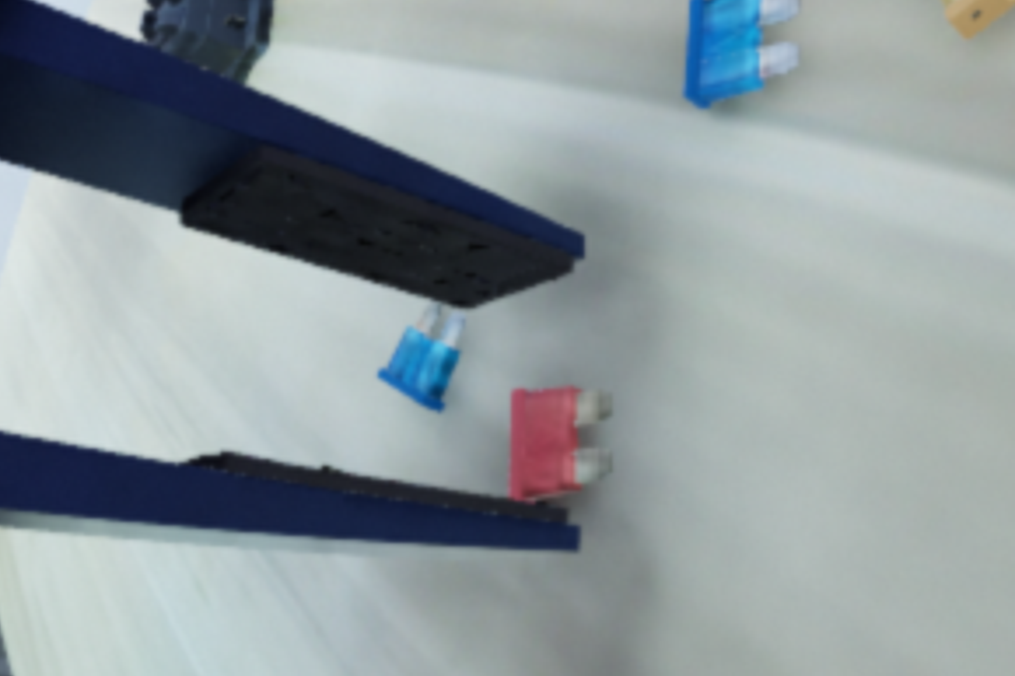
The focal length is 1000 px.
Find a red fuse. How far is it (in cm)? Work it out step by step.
Location: (537, 443)
Edge pixels: (560, 389), (560, 493)
Size in the image = 493 - 389 = 104 px
Actual size ~ 1.7 cm
Distance = focal length * actual size / size in the image = 1000 * 1.7 / 104 = 16.3 cm
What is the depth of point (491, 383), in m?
0.18
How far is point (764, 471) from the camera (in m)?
0.13
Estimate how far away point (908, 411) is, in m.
0.12
